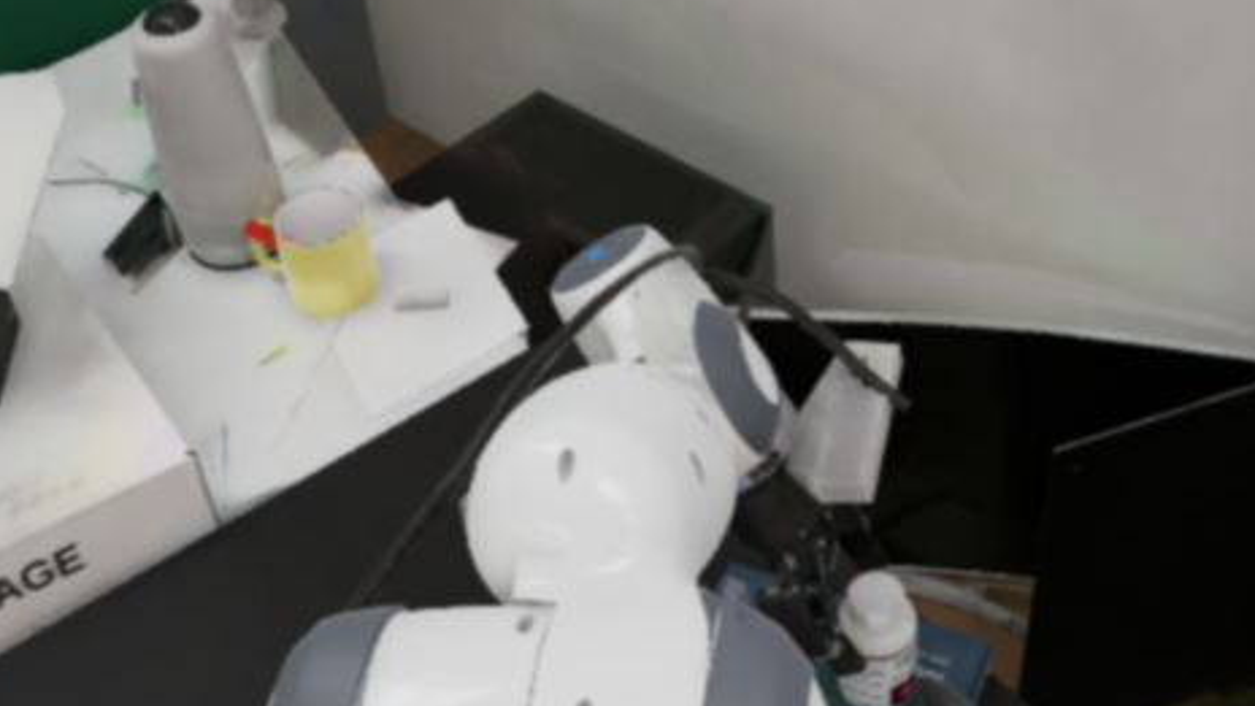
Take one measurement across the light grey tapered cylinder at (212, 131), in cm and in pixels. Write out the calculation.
Real size: about 9.6 cm
Endpoints: (156, 152), (259, 115)
Apparent size = sqrt((259 - 156)^2 + (152 - 115)^2) = 109 px
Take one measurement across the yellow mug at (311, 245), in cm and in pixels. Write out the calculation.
Real size: about 11.8 cm
Endpoints: (298, 192), (329, 316)
Apparent size = sqrt((329 - 298)^2 + (316 - 192)^2) = 128 px
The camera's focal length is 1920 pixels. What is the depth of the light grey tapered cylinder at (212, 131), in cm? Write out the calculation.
Depth = focal length * real size / apparent size = 1920 * 9.6 / 109 = 169.1 cm
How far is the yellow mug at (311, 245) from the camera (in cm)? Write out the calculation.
Depth = focal length * real size / apparent size = 1920 * 11.8 / 128 = 177.0 cm
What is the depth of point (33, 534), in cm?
145.6
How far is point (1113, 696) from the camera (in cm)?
209.4
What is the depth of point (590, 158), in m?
2.244
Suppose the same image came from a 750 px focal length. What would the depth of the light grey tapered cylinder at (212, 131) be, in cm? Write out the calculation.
Depth = focal length * real size / apparent size = 750 * 9.6 / 109 = 66.1 cm
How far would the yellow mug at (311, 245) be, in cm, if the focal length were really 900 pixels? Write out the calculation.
Depth = focal length * real size / apparent size = 900 * 11.8 / 128 = 83.0 cm
